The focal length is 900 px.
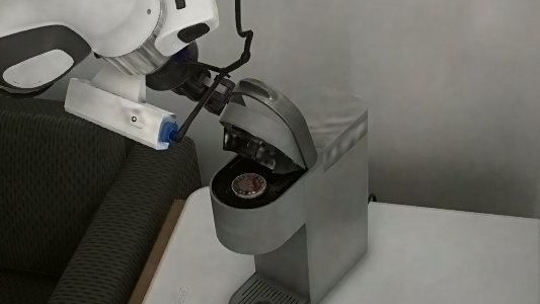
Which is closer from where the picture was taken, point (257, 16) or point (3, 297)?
point (257, 16)

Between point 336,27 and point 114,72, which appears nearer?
point 114,72

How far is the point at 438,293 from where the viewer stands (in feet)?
4.616

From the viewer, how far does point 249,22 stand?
1665mm

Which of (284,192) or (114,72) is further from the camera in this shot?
(284,192)

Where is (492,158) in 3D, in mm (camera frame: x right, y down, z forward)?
(428, 12, 1742)

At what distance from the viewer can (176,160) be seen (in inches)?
70.47

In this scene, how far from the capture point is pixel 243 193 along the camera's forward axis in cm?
119.7

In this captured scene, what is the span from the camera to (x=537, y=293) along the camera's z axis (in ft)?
4.578

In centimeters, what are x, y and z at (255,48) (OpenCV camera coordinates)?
(-2.7, -19.7, 170.0)

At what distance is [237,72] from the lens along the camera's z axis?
68.82 inches

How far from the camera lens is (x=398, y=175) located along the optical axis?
1.826 meters

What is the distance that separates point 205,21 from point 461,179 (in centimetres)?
102.7

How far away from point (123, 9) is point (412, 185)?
1.110 metres

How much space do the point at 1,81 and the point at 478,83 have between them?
1.013 metres

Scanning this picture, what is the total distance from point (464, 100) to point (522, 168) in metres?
0.192

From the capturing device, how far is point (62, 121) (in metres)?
1.655
